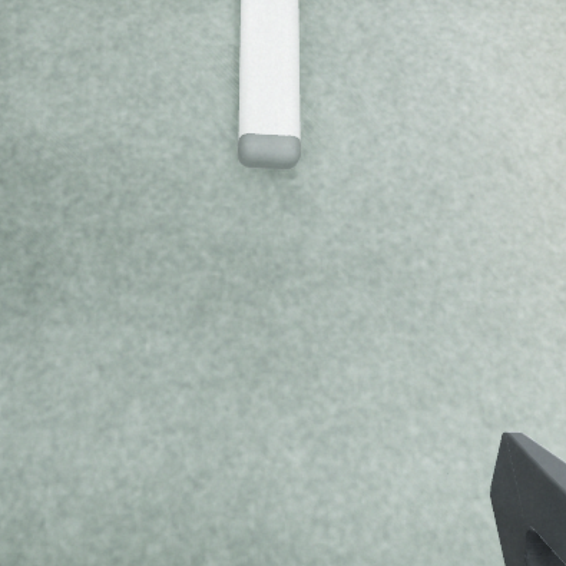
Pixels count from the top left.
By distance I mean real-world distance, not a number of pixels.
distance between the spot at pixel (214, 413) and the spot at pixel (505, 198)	37 centimetres.
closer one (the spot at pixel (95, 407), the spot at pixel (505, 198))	The spot at pixel (95, 407).
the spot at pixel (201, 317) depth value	74 centimetres.
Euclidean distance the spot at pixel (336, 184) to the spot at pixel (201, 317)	20 centimetres.
